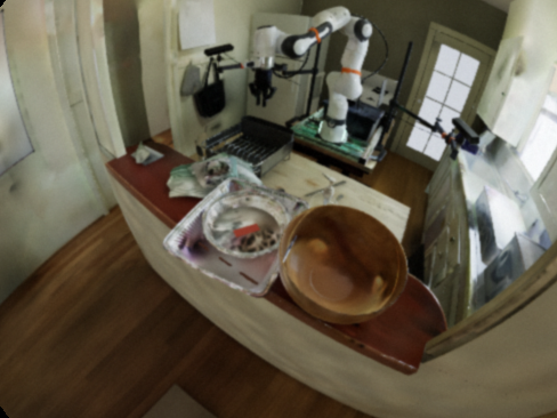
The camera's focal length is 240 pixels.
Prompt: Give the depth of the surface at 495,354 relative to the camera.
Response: 276 millimeters

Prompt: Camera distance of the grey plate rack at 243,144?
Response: 1197 millimeters

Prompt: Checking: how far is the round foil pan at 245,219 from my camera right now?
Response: 637 millimeters

